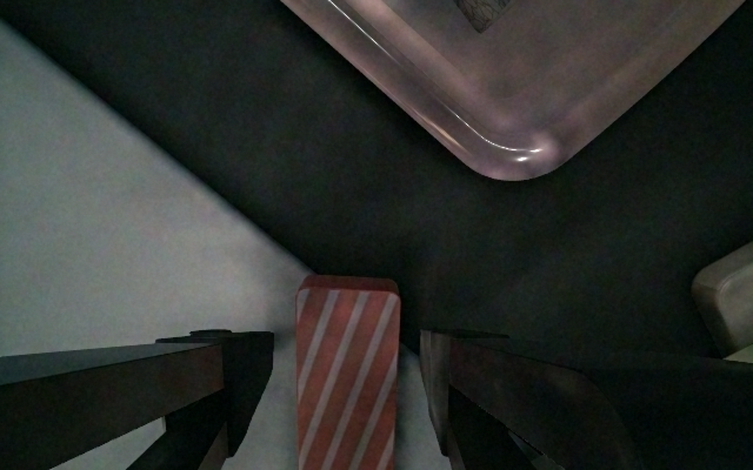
How much left-right adjustment before the fingers are lined up with the spot at pixel 640,18?
Answer:
7.1 cm right
From the wrist camera, does the spot at pixel 646,217 show up left or right of the gripper?
Answer:
Right
am i left of the spot at pixel 394,199
True or false?
Answer:
True
What's the distance from my viewpoint to the spot at pixel 394,199?
Answer:
10.7 cm
How far is the spot at pixel 640,18 beyond where the jaws currently end, along the gripper axis?
Answer:
0.7 cm
Along the gripper frame's vertical axis, how far is the spot at pixel 640,18 from where the gripper points?
Answer:
8.0 cm up
To point my fingers straight at the spot at pixel 646,217, up or down in my image?
Answer:
Up
how much further forward from fingertips to the spot at pixel 646,217
Answer:
1.2 cm
